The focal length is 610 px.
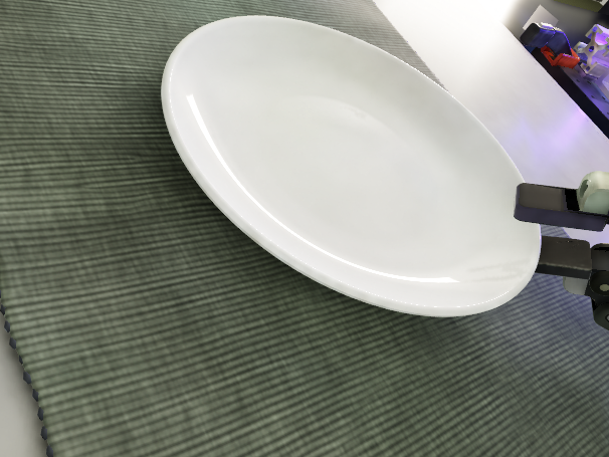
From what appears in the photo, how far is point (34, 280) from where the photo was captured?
0.644 ft

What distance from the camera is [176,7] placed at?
0.341 meters

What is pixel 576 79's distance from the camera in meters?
0.667

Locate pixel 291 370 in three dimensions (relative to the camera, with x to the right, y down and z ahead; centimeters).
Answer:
(-0.5, 5.1, 22.1)

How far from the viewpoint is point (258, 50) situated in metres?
0.323

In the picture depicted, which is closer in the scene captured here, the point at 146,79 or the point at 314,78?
the point at 146,79

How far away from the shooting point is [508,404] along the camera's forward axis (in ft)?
0.873

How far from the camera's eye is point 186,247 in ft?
0.768

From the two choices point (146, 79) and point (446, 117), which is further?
point (446, 117)

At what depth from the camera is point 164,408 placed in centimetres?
18.9

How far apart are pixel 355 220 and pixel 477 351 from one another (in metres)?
0.082

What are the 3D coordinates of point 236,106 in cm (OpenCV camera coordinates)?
(-3.2, -5.8, 29.0)

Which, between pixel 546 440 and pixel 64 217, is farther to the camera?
pixel 546 440

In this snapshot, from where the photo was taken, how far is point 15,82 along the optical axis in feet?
0.807

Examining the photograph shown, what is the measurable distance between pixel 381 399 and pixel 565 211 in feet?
0.384

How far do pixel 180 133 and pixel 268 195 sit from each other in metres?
0.046

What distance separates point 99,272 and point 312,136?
0.131 metres
